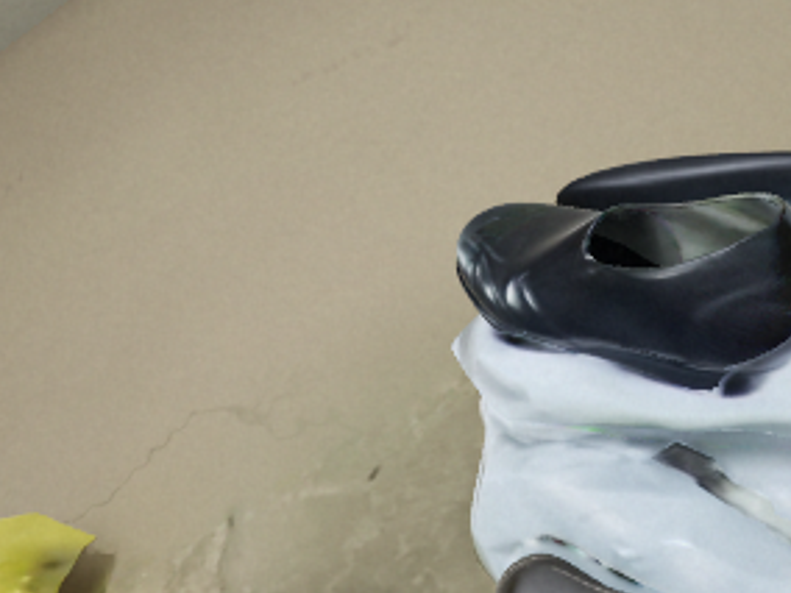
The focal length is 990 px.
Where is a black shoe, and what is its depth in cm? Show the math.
Position in the image: (630, 257)
Endpoints: (639, 203), (647, 372)
Size in pixels = √((647 - 639)² + (372 - 203)²) = 169 px
Real size ≈ 9.7 cm
Depth = focal length × real size / size in pixels = 990 × 9.7 / 169 = 56.8 cm
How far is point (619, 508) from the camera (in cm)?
59.2
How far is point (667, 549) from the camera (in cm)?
56.6
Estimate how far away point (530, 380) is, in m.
0.605
